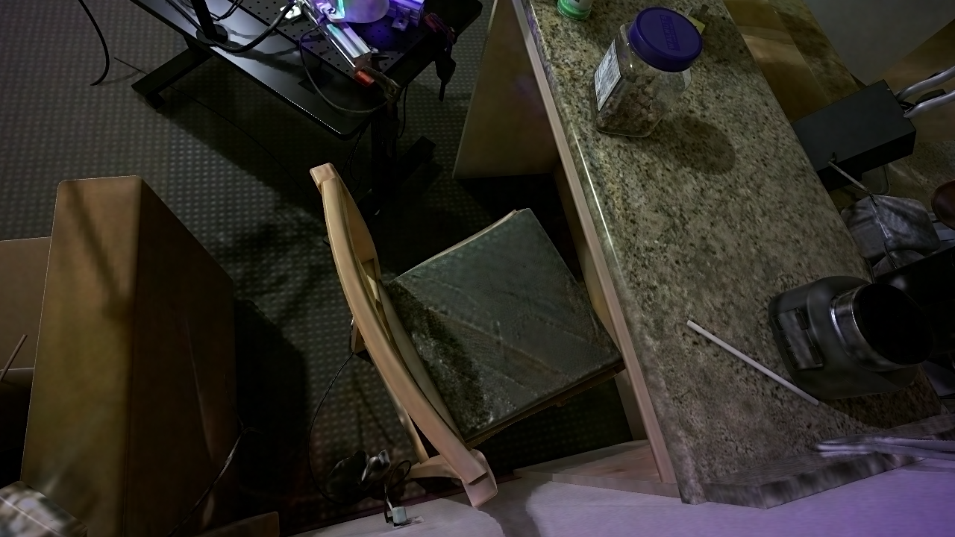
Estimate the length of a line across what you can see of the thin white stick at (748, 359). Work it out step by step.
Physical size ≈ 23.1 cm
Edge pixels: (687, 322), (818, 403)
Apparent size = √((818 - 687)² + (403 - 322)²) = 154 px
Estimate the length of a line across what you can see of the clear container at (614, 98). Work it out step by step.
Physical size ≈ 14.4 cm
Edge pixels: (599, 64), (665, 113)
Apparent size = √((665 - 599)² + (113 - 64)²) = 82 px
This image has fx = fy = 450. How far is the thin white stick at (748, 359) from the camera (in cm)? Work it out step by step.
Depth = focal length × physical size / apparent size = 450 × 23.1 / 154 = 67.5 cm
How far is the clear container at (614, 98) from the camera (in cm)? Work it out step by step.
Depth = focal length × physical size / apparent size = 450 × 14.4 / 82 = 79.0 cm
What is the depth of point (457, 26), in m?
1.18
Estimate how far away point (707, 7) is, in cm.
99.3
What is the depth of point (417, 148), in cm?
178.5
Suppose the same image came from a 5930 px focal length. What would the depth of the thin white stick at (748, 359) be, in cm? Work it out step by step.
Depth = focal length × physical size / apparent size = 5930 × 23.1 / 154 = 889.5 cm
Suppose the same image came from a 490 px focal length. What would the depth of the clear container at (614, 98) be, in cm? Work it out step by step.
Depth = focal length × physical size / apparent size = 490 × 14.4 / 82 = 86.0 cm
